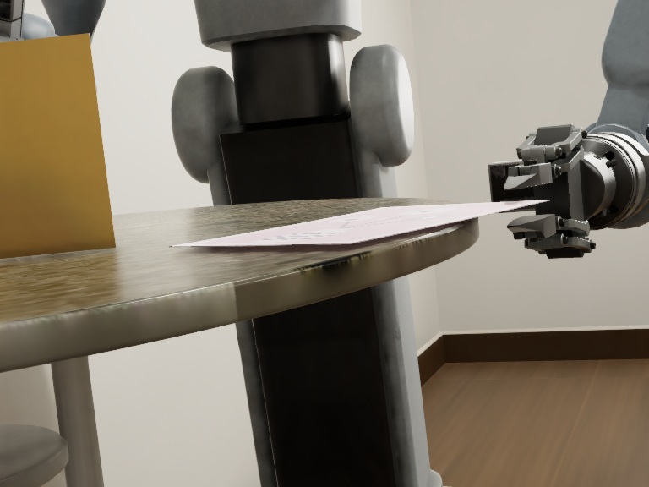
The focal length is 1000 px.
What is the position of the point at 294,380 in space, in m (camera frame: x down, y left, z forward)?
(0.170, 0.037, 1.233)

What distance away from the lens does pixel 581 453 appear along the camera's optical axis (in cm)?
241.9

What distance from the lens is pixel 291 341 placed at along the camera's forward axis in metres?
1.221

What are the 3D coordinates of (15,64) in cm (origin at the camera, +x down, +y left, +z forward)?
(-10.6, 18.4, 59.4)

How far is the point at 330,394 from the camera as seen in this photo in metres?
1.227

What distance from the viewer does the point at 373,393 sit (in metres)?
1.215

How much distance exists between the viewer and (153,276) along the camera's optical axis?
1.435ft

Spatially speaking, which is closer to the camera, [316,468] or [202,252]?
[202,252]

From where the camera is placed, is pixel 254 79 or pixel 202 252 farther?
pixel 254 79

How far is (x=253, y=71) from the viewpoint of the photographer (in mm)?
1140

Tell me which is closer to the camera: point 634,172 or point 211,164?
point 634,172

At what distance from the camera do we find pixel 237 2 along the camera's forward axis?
109.9 centimetres

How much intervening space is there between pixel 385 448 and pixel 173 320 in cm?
89.5

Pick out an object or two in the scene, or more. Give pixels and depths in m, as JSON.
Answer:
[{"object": "pink flower card", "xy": [368, 224], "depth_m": 0.557}]

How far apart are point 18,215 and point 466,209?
0.269m

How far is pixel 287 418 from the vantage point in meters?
1.248

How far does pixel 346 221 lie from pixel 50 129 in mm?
186

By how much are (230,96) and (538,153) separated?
2.089 ft
